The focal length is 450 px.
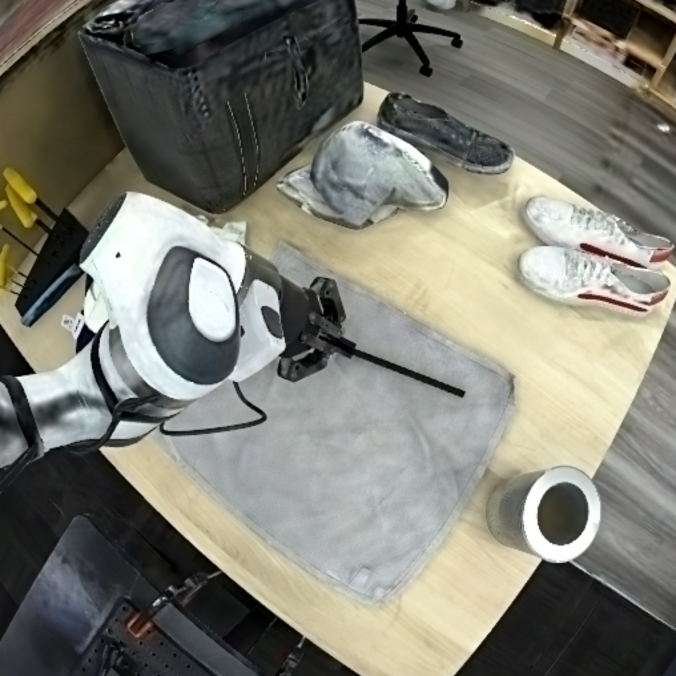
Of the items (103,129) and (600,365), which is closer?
(600,365)

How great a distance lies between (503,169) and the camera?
67.5 centimetres

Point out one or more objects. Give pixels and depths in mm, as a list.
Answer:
- dark fabric bin (242,81): 499 mm
- silver metal cylinder (564,494): 422 mm

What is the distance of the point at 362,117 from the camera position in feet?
2.497

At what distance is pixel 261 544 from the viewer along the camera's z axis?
52.8 centimetres

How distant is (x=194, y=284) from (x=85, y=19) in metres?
0.633

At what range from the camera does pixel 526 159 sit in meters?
1.763

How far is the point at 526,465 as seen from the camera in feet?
1.758

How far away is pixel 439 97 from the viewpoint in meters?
1.927

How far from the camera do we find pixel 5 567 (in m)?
1.329

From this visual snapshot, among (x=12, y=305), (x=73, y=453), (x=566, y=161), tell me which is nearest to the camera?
(x=73, y=453)

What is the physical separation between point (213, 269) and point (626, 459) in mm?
1541

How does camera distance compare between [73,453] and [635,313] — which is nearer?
[73,453]

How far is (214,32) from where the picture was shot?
0.457 meters

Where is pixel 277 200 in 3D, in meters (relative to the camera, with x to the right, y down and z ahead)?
(-0.100, -0.226, 0.706)

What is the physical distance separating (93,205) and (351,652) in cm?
86.4

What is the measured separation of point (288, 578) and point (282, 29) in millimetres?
712

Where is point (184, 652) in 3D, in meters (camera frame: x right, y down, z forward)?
(-0.224, 0.436, 0.493)
